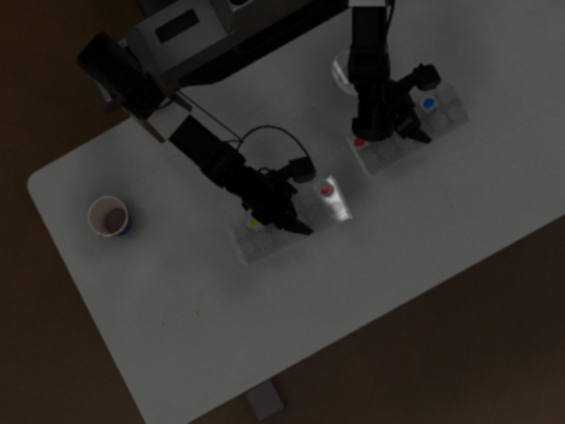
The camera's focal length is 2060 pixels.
1. Seen from the camera, which is farther off, point (535, 170) or point (15, 12)?
point (15, 12)
2. Between point (15, 12) and point (35, 264), what's the distance (m)? A rough figure will do. Just the number.
0.6
3. Given point (536, 357) and point (399, 236), return the one closer to the camera.
point (399, 236)
